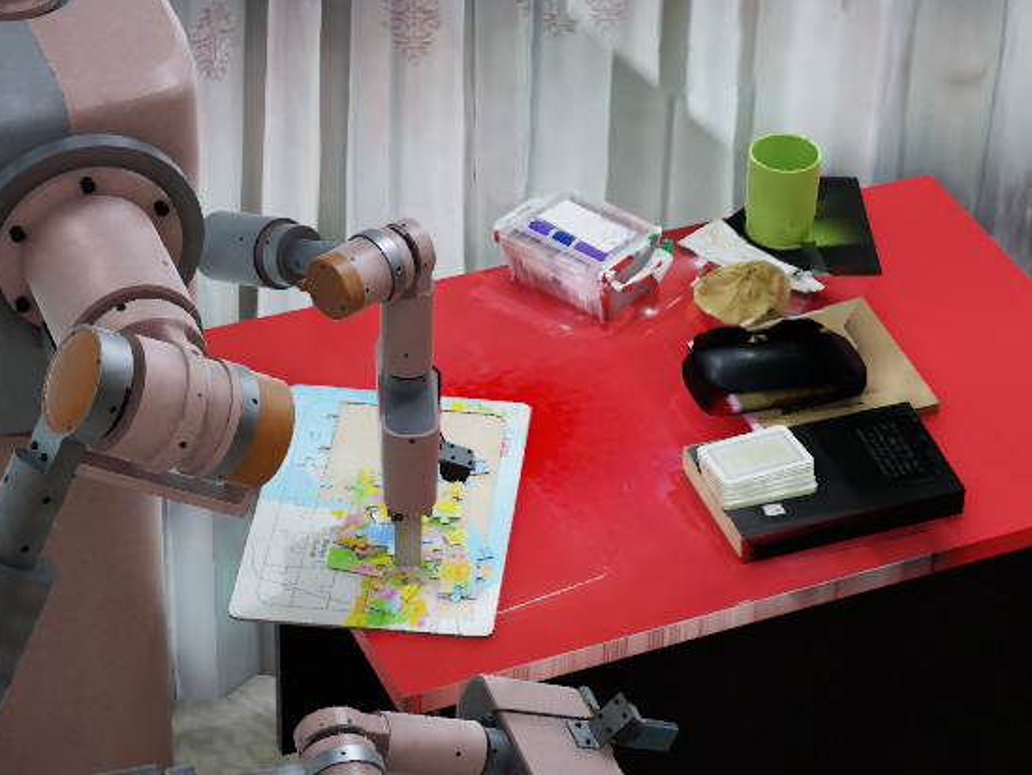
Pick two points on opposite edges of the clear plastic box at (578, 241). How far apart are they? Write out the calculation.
Actual span ≈ 10.8 cm
Opposite edges: (552, 297), (599, 199)
Span in pixels = √((599 - 552)² + (297 - 199)²) = 109 px
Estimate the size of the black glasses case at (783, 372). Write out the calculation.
Actual span ≈ 16.2 cm
Opposite edges: (686, 387), (862, 360)
Span in pixels = √((862 - 686)² + (387 - 360)²) = 178 px
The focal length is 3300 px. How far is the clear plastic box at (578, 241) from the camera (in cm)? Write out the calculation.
Depth = focal length · actual span / span in pixels = 3300 · 10.8 / 109 = 327.0 cm
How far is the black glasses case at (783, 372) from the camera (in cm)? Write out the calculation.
Depth = focal length · actual span / span in pixels = 3300 · 16.2 / 178 = 300.3 cm
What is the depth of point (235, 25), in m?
3.005
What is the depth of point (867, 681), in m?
2.955
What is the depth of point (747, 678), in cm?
289.3
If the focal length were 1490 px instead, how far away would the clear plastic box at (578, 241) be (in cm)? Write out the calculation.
Depth = focal length · actual span / span in pixels = 1490 · 10.8 / 109 = 147.6 cm
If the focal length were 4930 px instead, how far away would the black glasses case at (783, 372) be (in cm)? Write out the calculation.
Depth = focal length · actual span / span in pixels = 4930 · 16.2 / 178 = 448.7 cm
